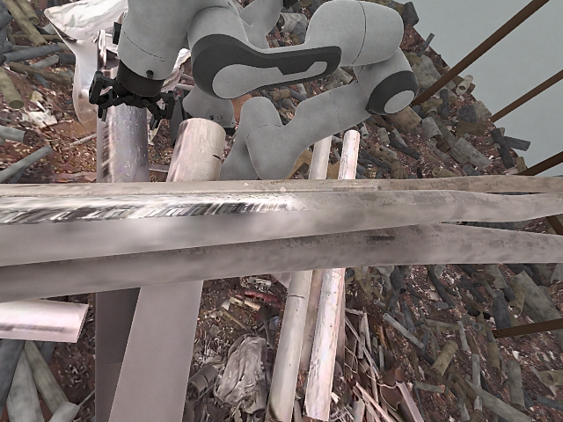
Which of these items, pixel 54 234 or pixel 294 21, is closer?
pixel 54 234

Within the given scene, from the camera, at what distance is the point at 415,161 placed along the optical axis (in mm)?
2113

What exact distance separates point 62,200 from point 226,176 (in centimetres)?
55.6

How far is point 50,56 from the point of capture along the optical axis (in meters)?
1.076

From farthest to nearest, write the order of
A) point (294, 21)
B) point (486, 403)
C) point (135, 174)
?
point (294, 21) > point (486, 403) > point (135, 174)

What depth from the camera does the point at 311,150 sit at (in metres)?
1.698

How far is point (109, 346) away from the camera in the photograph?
577mm

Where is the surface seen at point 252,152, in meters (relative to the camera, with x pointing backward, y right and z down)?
(-0.746, -0.073, -0.149)

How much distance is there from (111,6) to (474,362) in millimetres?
2031

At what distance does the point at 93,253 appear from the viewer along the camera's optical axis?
0.339 m

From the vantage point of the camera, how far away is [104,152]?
67.5cm

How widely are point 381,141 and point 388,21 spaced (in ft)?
5.425

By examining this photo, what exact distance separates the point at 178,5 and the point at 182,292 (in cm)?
44.1

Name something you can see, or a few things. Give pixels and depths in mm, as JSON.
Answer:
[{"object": "long pinkish-white pole", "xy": [328, 303], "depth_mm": 980}, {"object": "long curved beam", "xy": [106, 217], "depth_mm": 332}, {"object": "light grey cracked pole", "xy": [301, 285], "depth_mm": 983}]

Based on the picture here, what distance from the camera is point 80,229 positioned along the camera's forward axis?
32.0 cm

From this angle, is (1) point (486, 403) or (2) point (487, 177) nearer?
(2) point (487, 177)

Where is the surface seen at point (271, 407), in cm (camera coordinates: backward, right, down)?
(-81.7, -2.8, 55.0)

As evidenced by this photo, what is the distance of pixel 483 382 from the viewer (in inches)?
54.63
